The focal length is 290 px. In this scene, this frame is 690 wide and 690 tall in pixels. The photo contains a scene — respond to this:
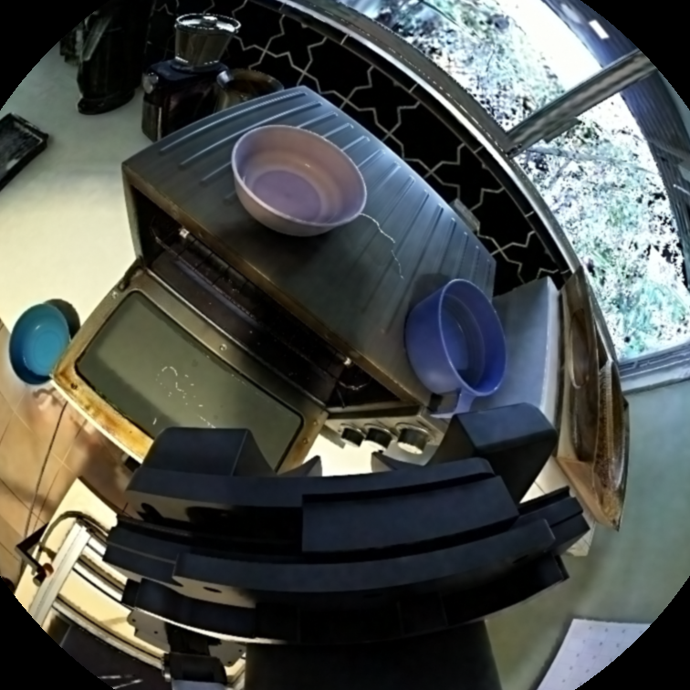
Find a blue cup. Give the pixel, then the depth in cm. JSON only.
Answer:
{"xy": [439, 335], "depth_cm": 21.0}

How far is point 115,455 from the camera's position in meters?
0.91

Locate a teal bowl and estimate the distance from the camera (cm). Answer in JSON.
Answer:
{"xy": [37, 337], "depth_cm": 25.1}

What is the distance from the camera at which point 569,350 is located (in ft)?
1.09

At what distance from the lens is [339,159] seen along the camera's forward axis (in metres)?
0.23

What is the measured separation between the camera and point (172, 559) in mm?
28

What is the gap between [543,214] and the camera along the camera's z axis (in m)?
0.46

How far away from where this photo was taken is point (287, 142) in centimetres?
21.2

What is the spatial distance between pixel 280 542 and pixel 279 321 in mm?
381

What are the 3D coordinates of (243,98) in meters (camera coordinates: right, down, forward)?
(-0.170, -0.411, 0.331)

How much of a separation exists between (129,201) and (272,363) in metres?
0.27

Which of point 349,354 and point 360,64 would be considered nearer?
point 349,354

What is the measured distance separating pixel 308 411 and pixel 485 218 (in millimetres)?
482

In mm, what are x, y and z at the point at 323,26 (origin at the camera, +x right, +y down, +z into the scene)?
(-37, -553, 272)

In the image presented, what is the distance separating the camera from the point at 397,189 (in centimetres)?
31.6

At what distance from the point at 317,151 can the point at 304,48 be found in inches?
15.02

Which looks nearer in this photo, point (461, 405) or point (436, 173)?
point (461, 405)

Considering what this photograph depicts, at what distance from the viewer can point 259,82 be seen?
37.5cm

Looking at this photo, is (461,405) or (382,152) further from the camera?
(382,152)
